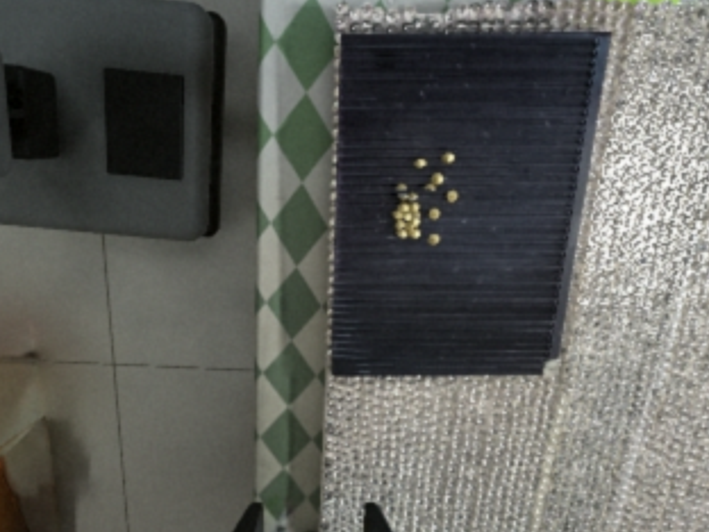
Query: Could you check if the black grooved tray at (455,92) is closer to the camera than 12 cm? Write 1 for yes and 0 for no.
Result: 0
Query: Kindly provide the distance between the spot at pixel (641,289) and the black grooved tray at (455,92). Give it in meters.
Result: Approximately 0.170 m.
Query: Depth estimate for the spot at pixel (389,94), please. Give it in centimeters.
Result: Close to 19.5 cm.
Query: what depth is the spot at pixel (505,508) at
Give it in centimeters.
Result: Looks like 30.4 cm.
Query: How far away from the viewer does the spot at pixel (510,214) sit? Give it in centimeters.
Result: 22.3 cm from the camera.
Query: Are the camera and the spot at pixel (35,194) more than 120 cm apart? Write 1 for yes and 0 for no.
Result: 0
